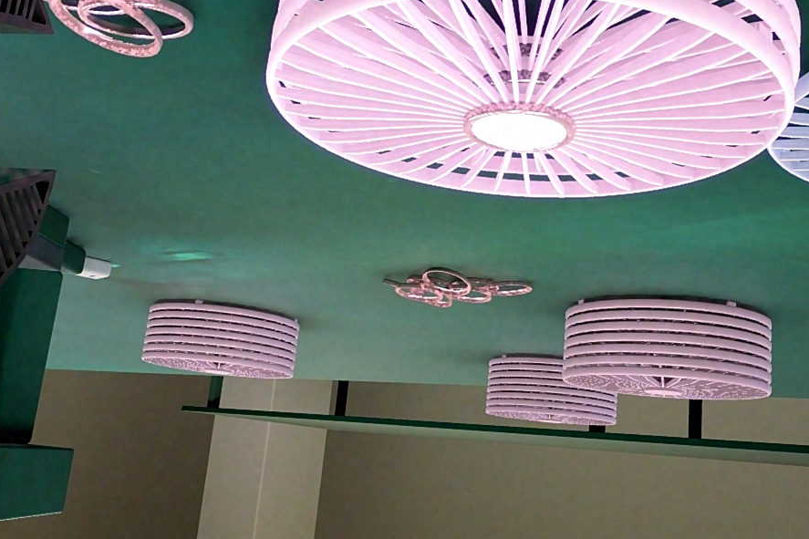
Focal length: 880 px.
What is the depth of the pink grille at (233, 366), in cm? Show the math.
Physical size ≈ 13.6 cm
Endpoints: (142, 355), (293, 374)
Size in the image = √((293 - 142)² + (374 - 355)²) = 152 px
Distance = focal length × physical size / size in the image = 880 × 13.6 / 152 = 78.7 cm
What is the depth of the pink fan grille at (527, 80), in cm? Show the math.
Physical size ≈ 13.4 cm
Endpoints: (266, 71), (794, 91)
Size in the image = √((794 - 266)² + (91 - 71)²) = 528 px
Distance = focal length × physical size / size in the image = 880 × 13.4 / 528 = 22.3 cm
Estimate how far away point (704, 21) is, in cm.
18.5
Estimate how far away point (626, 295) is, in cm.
58.6
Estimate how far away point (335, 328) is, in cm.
87.7
